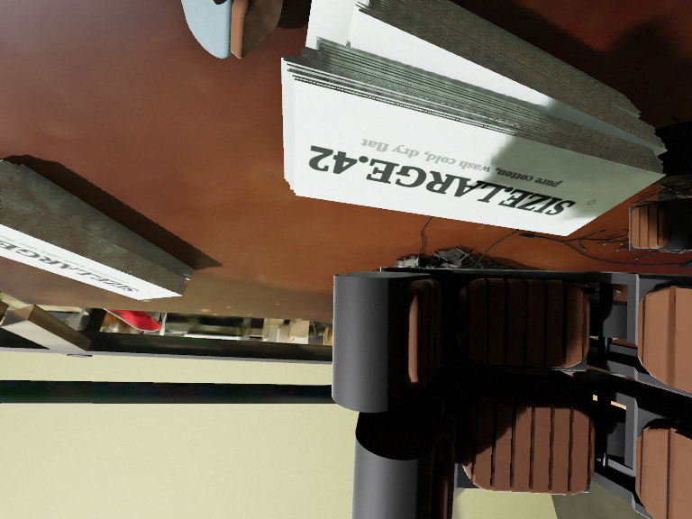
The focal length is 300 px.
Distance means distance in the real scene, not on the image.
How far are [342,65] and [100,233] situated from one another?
18.6 cm

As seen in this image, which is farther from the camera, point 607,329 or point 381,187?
point 381,187

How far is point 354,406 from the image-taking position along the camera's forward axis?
4.3cm

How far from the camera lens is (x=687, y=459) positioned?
0.050 metres

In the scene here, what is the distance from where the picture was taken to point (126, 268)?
192mm

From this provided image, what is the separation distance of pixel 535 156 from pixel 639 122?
0.200 feet

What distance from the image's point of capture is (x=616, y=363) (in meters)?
0.063

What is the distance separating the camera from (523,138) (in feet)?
0.276

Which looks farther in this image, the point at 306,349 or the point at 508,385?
the point at 306,349

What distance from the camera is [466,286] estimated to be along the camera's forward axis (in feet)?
0.205

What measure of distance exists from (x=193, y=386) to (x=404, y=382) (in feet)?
2.361

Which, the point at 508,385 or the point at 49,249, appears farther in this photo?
the point at 49,249

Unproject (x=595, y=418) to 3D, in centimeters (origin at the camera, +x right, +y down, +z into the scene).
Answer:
(5.5, 3.5, 6.6)

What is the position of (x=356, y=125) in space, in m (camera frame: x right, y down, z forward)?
(0.003, -0.034, 0.076)

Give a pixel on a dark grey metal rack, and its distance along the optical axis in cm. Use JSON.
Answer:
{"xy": [31, 329], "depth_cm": 34.8}

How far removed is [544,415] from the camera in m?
0.059

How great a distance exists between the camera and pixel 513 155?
8.8 centimetres

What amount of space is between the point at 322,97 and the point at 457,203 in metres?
0.059
